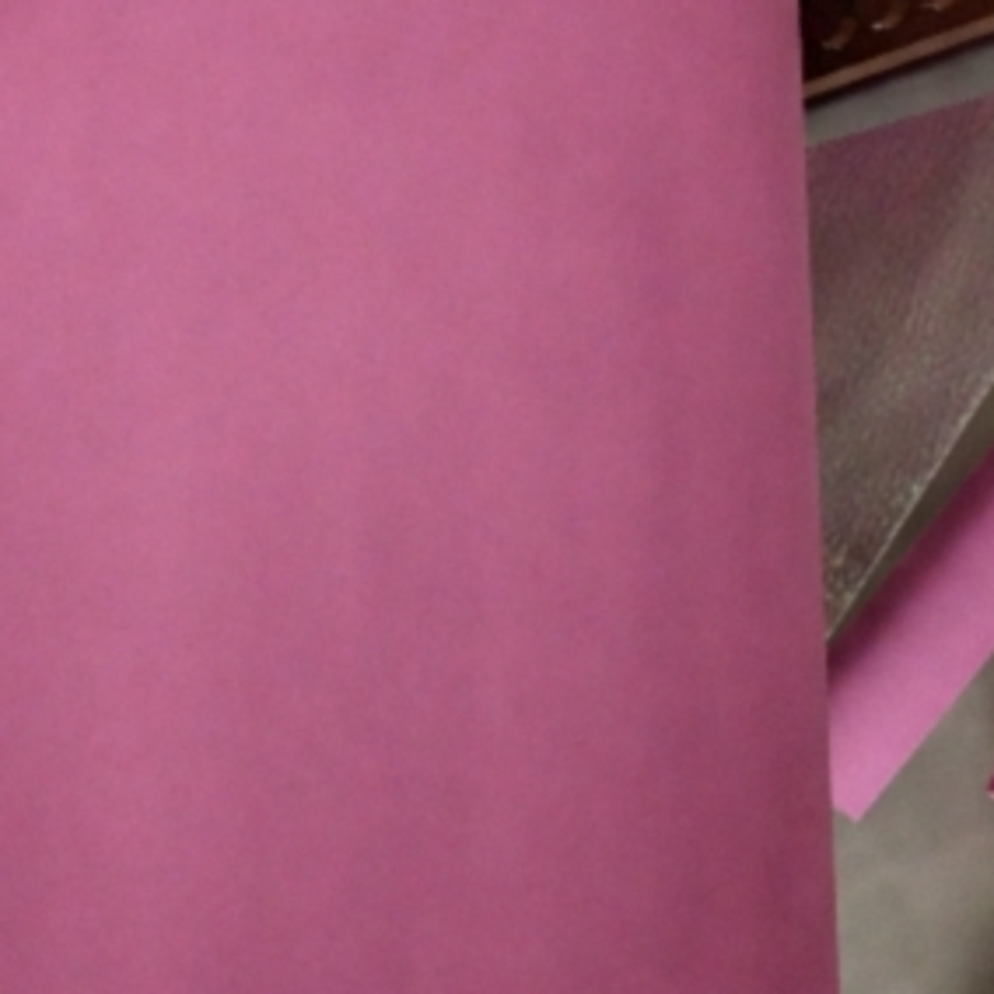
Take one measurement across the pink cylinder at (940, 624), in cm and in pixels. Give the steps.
Actual size ≈ 5.2 cm
Opposite edges: (885, 580), (986, 661)
Apparent size = √((986 - 885)² + (661 - 580)²) = 129 px
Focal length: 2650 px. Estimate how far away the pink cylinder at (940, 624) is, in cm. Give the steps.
Distance from the camera = focal length · actual size / apparent size = 2650 · 5.2 / 129 = 106.8 cm
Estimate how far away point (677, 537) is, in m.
0.12
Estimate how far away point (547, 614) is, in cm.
11.4
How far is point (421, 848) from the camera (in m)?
0.11
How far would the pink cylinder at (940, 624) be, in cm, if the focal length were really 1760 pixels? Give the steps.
Distance from the camera = focal length · actual size / apparent size = 1760 · 5.2 / 129 = 70.9 cm
